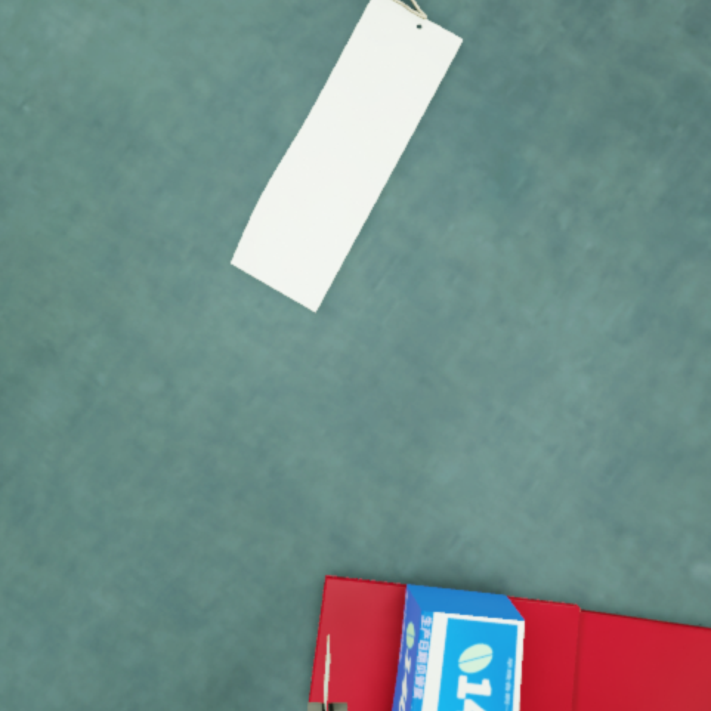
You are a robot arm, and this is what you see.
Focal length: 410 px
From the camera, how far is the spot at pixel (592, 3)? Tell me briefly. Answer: Maybe 0.322 m.
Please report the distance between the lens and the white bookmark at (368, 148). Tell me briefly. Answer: Estimated at 0.284 m.
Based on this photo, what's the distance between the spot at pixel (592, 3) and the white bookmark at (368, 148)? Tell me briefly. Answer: It comes to 0.184 m.
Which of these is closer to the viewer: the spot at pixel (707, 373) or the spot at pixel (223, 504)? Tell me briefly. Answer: Looks like the spot at pixel (223, 504).
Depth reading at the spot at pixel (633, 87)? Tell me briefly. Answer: Close to 0.313 m.
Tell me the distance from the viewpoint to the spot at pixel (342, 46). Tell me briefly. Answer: Close to 0.298 m.
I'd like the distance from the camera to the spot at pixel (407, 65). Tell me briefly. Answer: I'd say 0.298 m.
